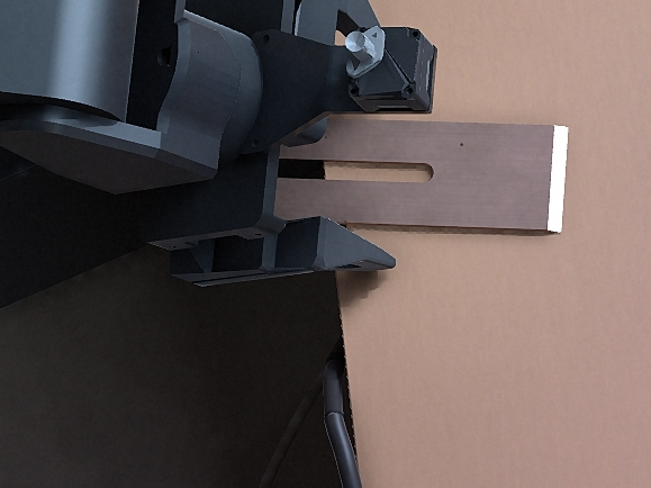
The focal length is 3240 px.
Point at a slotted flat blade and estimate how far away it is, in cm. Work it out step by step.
Pixel: (488, 170)
Opposite edges: (418, 226), (422, 121)
Size in pixels = sqrt((422 - 418)**2 + (226 - 121)**2) = 105 px
Physical size ~ 4.3 cm
Depth = focal length * physical size / size in pixels = 3240 * 4.3 / 105 = 132.7 cm
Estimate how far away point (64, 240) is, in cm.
202.9
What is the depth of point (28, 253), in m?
2.03
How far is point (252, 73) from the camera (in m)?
1.19
